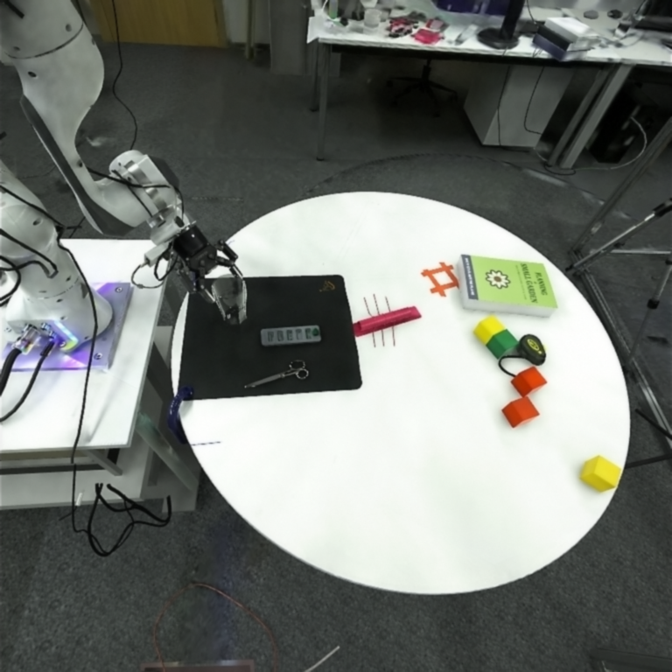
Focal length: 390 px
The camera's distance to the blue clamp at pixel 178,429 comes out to 35.0 inches.
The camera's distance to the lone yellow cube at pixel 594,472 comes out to 32.7 inches.
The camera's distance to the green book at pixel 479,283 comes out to 43.9 inches.
